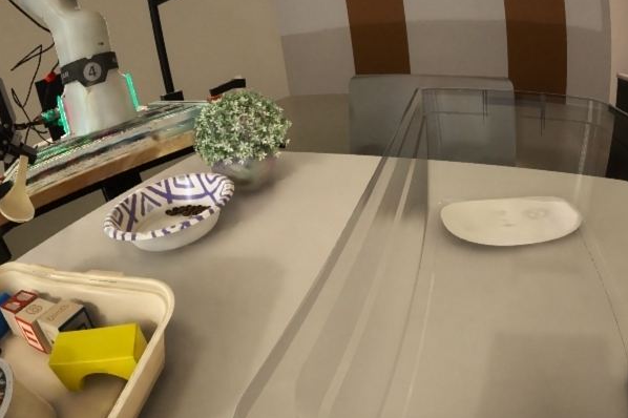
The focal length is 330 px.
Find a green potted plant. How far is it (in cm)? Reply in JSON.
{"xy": [233, 137], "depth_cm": 34.9}
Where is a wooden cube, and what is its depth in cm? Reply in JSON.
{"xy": [36, 333], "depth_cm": 17.5}
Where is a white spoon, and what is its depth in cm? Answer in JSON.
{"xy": [18, 211], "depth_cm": 23.4}
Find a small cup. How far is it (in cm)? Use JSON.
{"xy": [8, 396], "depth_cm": 10.1}
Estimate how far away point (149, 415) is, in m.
0.148
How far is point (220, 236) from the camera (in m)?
0.323
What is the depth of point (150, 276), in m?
0.275
